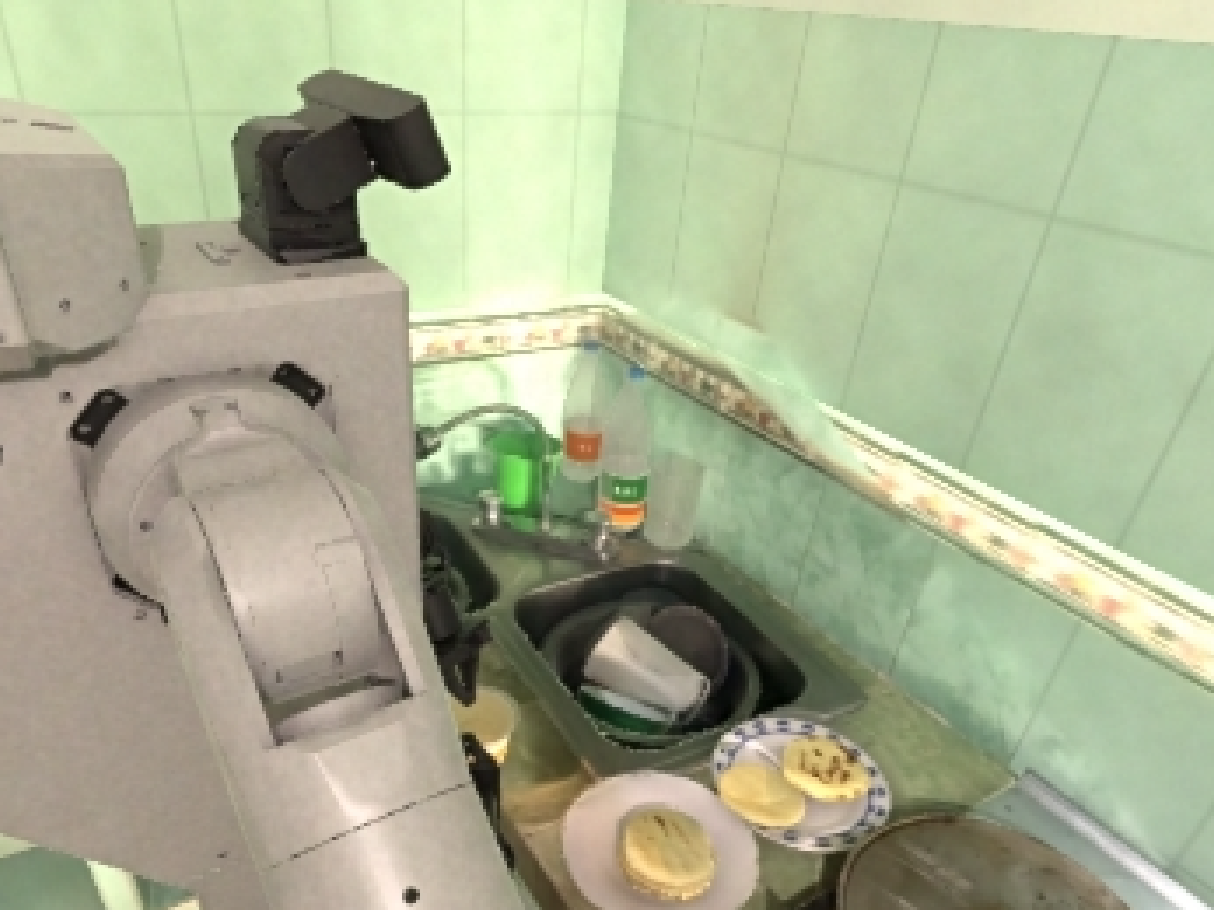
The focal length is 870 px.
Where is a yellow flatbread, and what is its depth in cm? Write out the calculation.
Location: (655, 834)
Edges: (622, 847), (712, 847)
Apparent size = 712 − 622 = 90 px
Real size ≈ 9.8 cm
Depth = focal length × real size / apparent size = 870 × 9.8 / 90 = 94.7 cm
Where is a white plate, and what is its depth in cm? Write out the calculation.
Location: (579, 845)
Edges: (570, 807), (748, 896)
Apparent size = √((748 − 570)² + (896 − 807)²) = 199 px
Real size ≈ 21.9 cm
Depth = focal length × real size / apparent size = 870 × 21.9 / 199 = 95.7 cm
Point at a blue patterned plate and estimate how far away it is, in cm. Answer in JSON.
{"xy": [771, 740], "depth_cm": 114.6}
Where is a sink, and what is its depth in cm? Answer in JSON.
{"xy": [652, 575], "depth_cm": 150.6}
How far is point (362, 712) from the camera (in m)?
0.430
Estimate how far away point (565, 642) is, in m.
1.411
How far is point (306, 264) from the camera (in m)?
0.556
